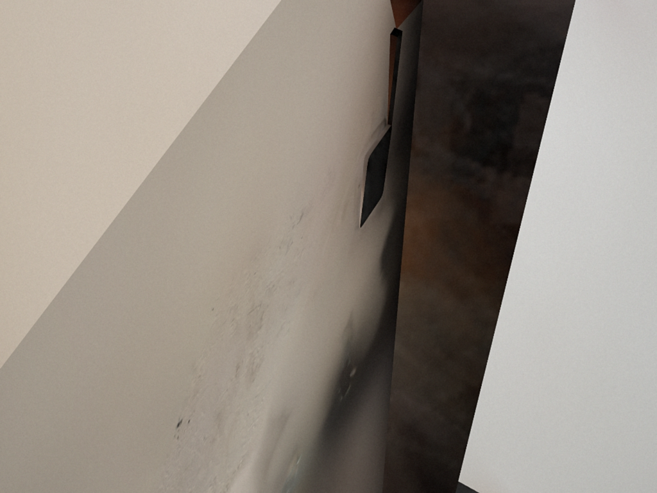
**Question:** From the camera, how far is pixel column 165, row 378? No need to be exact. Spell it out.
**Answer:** Forty-six inches

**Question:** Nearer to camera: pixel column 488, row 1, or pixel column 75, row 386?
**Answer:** Pixel column 75, row 386

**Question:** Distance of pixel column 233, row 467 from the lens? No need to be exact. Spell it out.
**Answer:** Fifty-seven inches

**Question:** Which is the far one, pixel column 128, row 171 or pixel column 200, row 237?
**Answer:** Pixel column 200, row 237

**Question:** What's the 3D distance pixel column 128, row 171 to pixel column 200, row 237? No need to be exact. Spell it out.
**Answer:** Seven inches

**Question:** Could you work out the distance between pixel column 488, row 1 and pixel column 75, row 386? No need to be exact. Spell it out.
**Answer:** Twenty-seven inches

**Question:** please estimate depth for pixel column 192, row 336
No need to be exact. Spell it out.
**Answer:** Forty-seven inches

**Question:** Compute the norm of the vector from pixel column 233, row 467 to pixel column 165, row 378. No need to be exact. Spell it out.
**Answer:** Twelve inches

